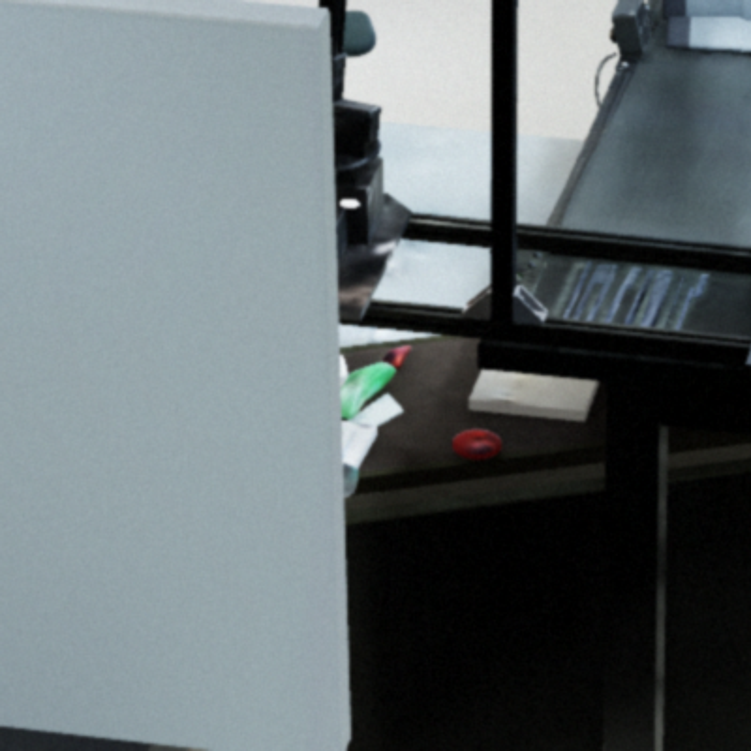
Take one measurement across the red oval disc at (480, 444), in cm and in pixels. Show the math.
Actual size ≈ 4.5 cm
Opposite edges: (452, 444), (501, 444)
Apparent size = 501 − 452 = 49 px
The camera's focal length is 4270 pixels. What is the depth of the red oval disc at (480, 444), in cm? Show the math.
Depth = focal length × actual size ÷ apparent size = 4270 × 4.5 ÷ 49 = 392.1 cm
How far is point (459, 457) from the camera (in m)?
3.957
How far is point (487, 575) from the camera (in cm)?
399.3
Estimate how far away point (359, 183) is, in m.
3.902
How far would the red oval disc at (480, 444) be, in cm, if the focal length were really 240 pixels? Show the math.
Depth = focal length × actual size ÷ apparent size = 240 × 4.5 ÷ 49 = 22.0 cm
